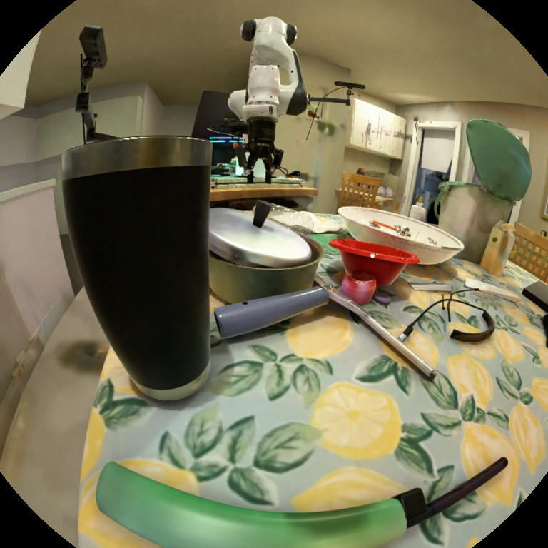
Distance of the green handled utensil located at (203, 519) from the lens, in cm? Answer: approximately 6.2 centimetres
Distance of the black tumbler located at (158, 204) from the lens, in cm? Answer: approximately 8.5 centimetres
Distance of point (405, 452) from the lens, in cm? Answer: approximately 11.5 centimetres
Distance of the green lidded container located at (494, 158) from the lens, in cm? Answer: approximately 36.3 centimetres
